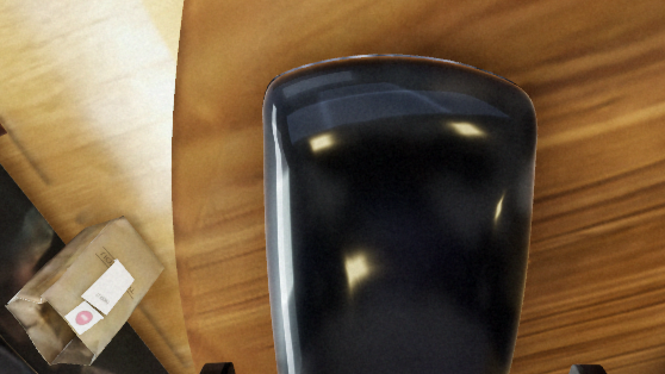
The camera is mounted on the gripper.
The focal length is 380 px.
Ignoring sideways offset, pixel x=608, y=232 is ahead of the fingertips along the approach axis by 1.5cm.
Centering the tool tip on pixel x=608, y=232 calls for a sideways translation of 6.2cm right.
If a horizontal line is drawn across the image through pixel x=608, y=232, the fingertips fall below it.
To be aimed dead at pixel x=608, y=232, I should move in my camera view up.
